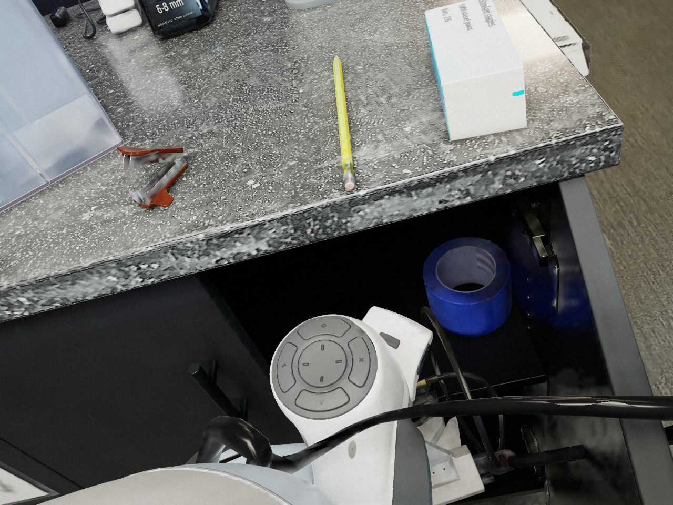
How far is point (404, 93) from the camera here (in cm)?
44.0

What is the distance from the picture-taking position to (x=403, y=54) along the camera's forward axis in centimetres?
48.1

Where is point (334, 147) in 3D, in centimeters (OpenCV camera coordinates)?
(-0.2, -8.0, 41.6)

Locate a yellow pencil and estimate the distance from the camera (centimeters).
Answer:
(336,66), 48.5 centimeters

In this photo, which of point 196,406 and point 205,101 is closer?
point 205,101

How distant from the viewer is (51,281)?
408 millimetres

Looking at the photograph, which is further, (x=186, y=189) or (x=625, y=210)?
(x=625, y=210)

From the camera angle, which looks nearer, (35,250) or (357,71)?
(35,250)

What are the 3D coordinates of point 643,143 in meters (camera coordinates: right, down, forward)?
(0.862, -0.304, 1.522)

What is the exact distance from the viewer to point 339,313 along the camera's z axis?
0.792 meters

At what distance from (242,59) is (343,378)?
374mm

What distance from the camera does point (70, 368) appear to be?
512 mm

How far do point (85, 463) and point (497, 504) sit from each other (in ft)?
2.398

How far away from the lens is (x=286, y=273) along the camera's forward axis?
2.874 feet

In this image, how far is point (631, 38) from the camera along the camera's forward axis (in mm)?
1870

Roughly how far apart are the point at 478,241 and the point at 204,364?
0.385 meters

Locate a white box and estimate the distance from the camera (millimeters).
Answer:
[477,58], 362 millimeters

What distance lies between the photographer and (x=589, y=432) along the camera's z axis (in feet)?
1.194

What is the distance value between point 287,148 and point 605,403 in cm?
29.9

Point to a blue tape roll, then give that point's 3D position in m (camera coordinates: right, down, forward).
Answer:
(496, 275), at (0.197, 0.028, 0.669)
